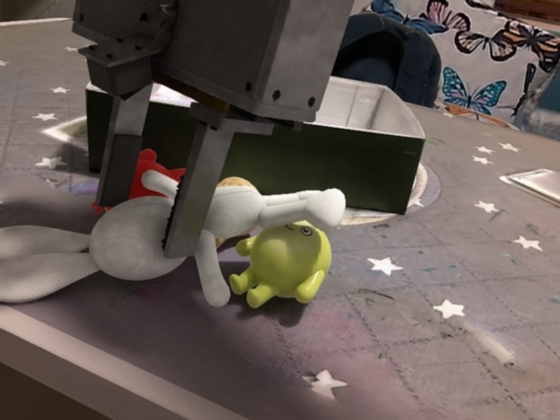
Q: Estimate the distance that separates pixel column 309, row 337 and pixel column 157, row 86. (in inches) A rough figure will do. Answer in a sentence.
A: Pixel column 157, row 86 lies at a distance from pixel column 309, row 337 of about 15 inches.
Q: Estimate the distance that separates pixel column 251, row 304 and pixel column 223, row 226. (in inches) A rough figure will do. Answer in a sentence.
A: Pixel column 223, row 226 lies at a distance from pixel column 251, row 304 of about 2 inches.
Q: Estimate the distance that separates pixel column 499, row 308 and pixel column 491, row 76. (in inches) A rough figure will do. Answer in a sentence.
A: Pixel column 491, row 76 lies at a distance from pixel column 499, row 308 of about 65 inches.
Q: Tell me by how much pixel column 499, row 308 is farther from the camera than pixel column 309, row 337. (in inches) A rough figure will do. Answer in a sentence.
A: With pixel column 309, row 337 set to zero depth, pixel column 499, row 308 sits at 2 inches.
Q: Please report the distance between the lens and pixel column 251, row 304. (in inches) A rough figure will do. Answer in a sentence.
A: In this image, the depth of pixel column 251, row 304 is roughly 13 inches.
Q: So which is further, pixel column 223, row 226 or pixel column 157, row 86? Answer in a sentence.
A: Of pixel column 223, row 226 and pixel column 157, row 86, the one sitting further away is pixel column 157, row 86.
